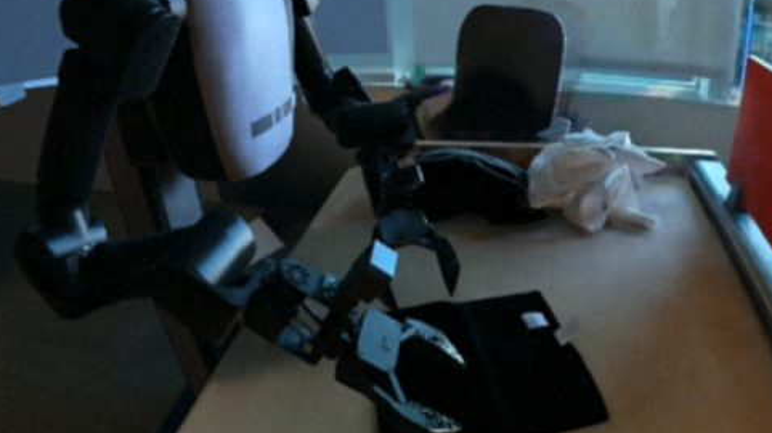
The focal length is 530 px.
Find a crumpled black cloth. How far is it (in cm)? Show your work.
Location: (511, 209)
Edge pixels: (491, 187), (543, 219)
Apparent span = √((543 - 491)² + (219 - 187)²) = 61 px
True span ≈ 13.7 cm
Distance from the camera = focal length × true span / apparent span = 530 × 13.7 / 61 = 119.0 cm
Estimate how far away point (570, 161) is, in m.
1.156
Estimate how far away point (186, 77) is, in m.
0.622
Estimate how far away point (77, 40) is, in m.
0.487
